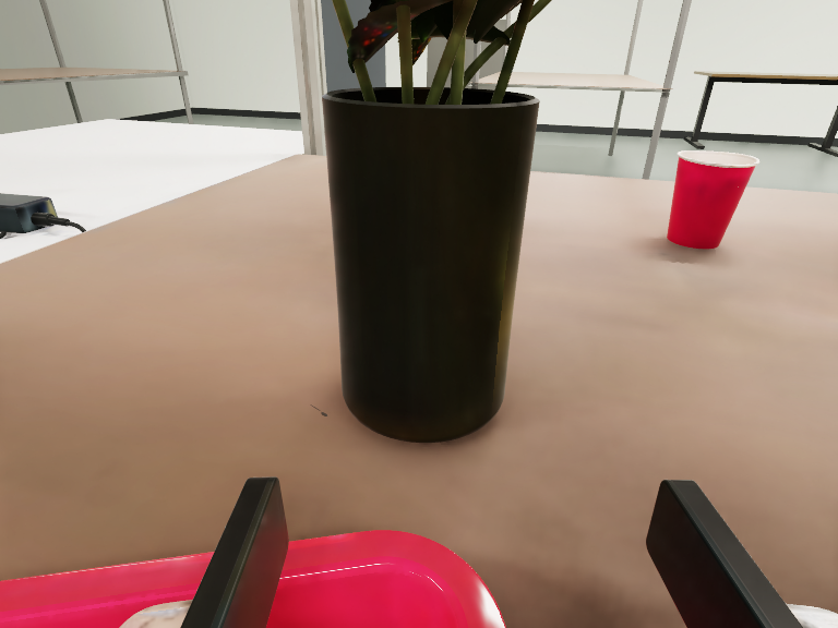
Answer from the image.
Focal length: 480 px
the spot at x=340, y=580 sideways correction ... Left 0.04 meters
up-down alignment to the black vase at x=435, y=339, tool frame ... Down 0.01 meters
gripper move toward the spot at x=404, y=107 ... Left 0.02 meters / up 0.09 meters / forward 0.09 meters
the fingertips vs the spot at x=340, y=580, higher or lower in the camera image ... Higher
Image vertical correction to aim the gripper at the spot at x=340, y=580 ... Down
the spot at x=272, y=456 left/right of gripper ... Left
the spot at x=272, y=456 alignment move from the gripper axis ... Left 0.09 meters / down 0.07 meters
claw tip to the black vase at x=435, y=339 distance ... 0.10 meters
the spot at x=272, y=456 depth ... 0.24 meters
